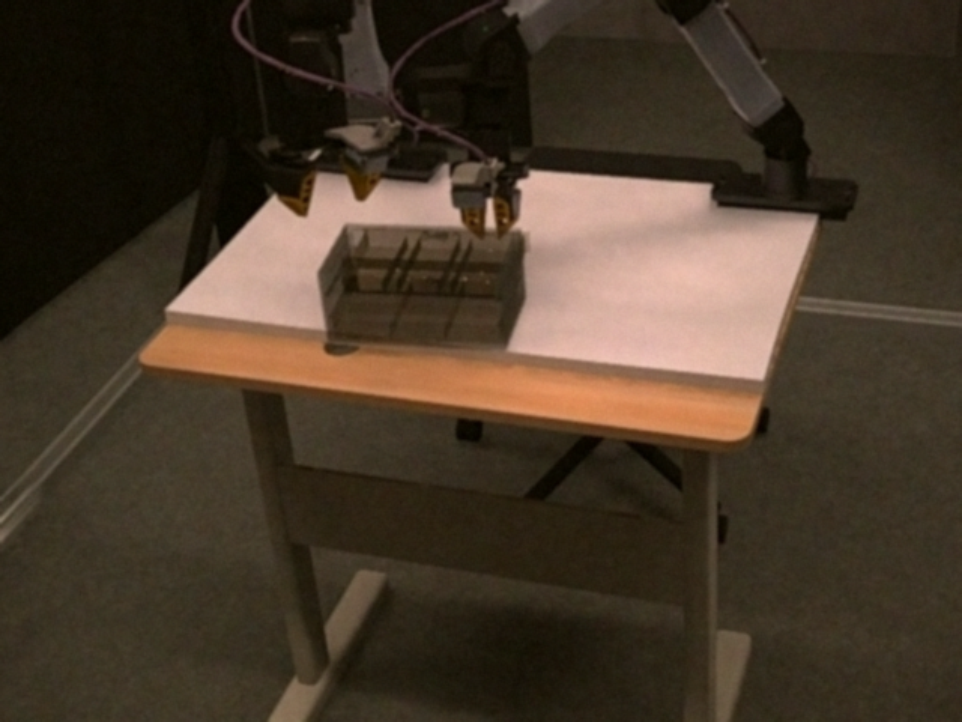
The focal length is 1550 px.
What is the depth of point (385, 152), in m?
1.852
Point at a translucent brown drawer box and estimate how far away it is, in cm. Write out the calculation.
Position in the image: (363, 294)
Endpoints: (317, 281), (525, 290)
Apparent span = √((525 − 317)² + (290 − 281)²) = 208 px
True span ≈ 26.6 cm
Distance = focal length × true span ÷ apparent span = 1550 × 26.6 ÷ 208 = 198.2 cm
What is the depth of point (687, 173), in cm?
269.7
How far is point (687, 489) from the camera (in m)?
1.978
